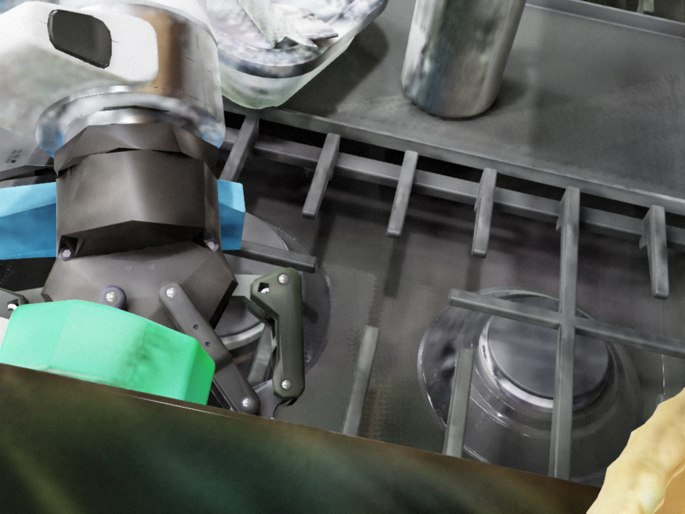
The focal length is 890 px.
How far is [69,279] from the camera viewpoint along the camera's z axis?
0.384 metres

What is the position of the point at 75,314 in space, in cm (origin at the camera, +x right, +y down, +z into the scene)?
(-8.8, 1.9, 29.3)

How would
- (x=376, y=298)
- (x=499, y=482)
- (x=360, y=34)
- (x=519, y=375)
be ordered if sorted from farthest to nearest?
(x=360, y=34) → (x=376, y=298) → (x=519, y=375) → (x=499, y=482)

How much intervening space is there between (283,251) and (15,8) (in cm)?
24.1

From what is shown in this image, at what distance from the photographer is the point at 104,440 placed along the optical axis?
22.2 centimetres

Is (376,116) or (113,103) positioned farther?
(376,116)

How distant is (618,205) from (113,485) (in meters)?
0.577

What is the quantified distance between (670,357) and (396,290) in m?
0.195

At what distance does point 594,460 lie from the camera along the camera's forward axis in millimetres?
552

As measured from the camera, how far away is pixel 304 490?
8.65 inches

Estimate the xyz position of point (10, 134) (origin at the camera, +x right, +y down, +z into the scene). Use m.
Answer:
(-0.236, -0.087, 0.629)

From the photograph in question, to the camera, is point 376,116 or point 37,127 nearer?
point 37,127

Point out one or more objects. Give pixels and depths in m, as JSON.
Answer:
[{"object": "wrapper", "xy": [264, 15], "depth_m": 0.608}]

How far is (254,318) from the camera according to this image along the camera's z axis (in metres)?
0.554

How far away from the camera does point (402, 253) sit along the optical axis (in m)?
0.653

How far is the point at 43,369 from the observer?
277 millimetres

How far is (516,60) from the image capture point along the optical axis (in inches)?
28.33

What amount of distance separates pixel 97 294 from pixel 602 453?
0.336m
